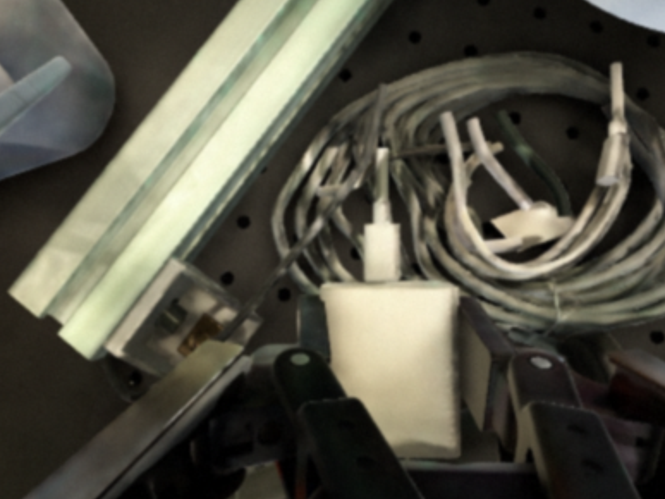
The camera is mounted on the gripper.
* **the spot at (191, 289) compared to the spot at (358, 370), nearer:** spot at (358, 370)
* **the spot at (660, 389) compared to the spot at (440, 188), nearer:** spot at (660, 389)
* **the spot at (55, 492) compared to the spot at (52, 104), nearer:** spot at (55, 492)
